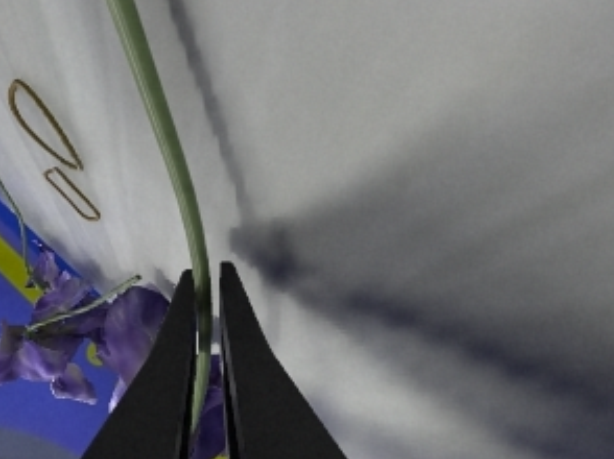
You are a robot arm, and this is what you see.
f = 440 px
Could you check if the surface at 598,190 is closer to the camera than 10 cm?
yes
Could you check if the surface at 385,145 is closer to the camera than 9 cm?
yes
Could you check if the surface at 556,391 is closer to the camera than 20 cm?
yes
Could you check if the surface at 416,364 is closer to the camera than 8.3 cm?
no
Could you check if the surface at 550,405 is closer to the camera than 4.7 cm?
no
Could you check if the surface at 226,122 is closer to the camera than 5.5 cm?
no
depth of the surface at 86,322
37 cm
